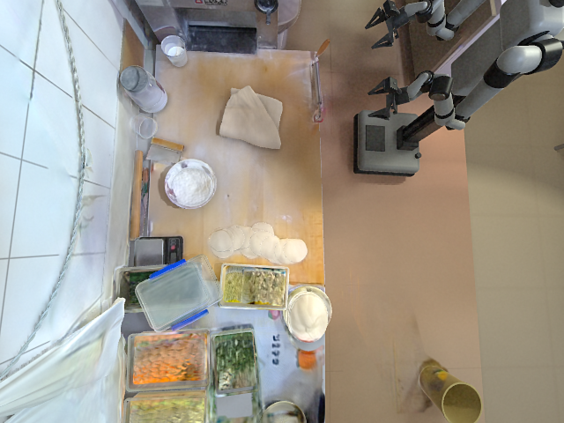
- Depth estimate for the large folded sheet near (239, 113), please. Use cm. Digits only.
= 119.6
- I want the one farther from the camera, the clear box lid near (210, 285) or the surface at (404, 126).
= surface at (404, 126)
- For this image, determine the depth of the wooden rolling pin near (137, 208). Use cm. Digits only.
= 116.1
